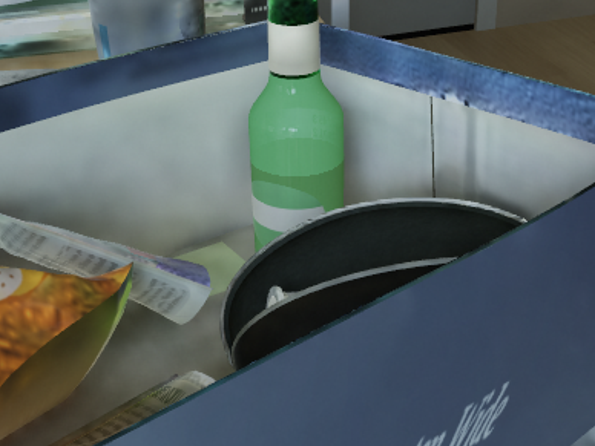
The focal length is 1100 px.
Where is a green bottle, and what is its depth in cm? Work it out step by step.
Pixel: (305, 121)
Edges: (249, 113), (343, 113)
Span in pixels = 343 − 249 = 94 px
Actual span ≈ 4.6 cm
Depth = focal length × actual span / span in pixels = 1100 × 4.6 / 94 = 53.8 cm
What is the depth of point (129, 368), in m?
0.533
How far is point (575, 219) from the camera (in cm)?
39.2
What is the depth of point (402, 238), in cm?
52.8
